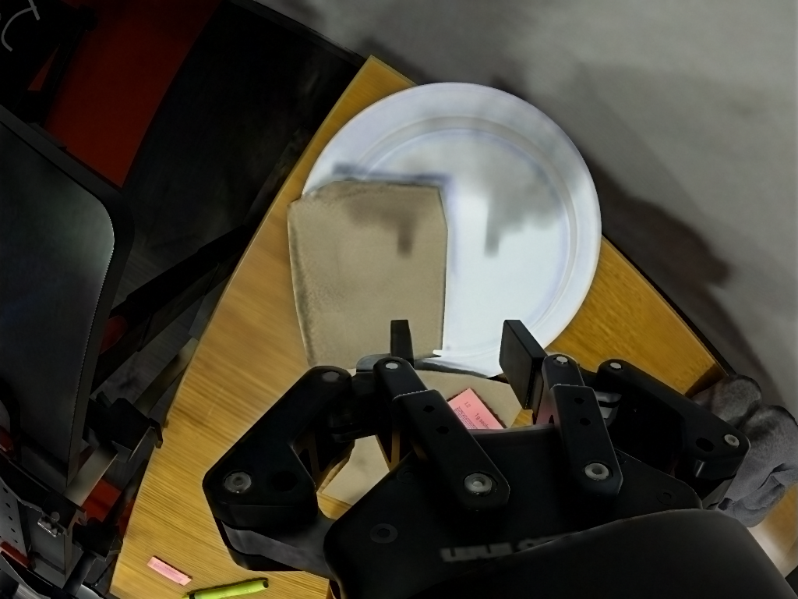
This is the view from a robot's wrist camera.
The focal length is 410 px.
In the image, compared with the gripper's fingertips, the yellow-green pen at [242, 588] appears lower.
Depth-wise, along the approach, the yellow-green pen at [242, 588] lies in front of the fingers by 0.07 m.
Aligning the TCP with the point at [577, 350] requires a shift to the right.
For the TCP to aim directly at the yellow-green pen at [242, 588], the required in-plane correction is 0.19 m to the left and 0.34 m down.
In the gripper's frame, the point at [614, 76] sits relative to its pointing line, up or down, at 0.15 m up.
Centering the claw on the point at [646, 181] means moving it 0.28 m to the right and 0.07 m up.
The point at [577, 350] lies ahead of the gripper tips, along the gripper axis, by 0.08 m.
